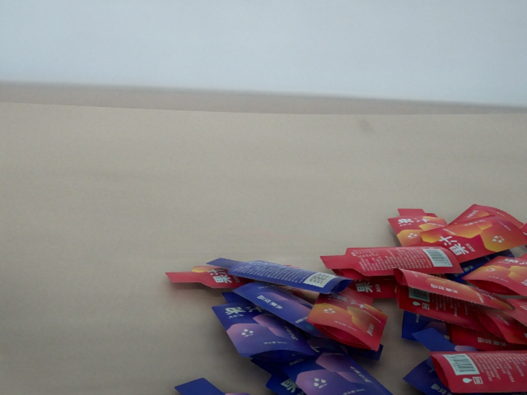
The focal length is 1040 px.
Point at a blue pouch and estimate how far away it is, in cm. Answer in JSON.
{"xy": [280, 277], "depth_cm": 95.5}
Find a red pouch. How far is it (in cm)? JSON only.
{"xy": [369, 259], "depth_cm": 102.6}
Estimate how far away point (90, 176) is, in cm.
120.2
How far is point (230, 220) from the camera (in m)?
1.146
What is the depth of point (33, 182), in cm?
116.2
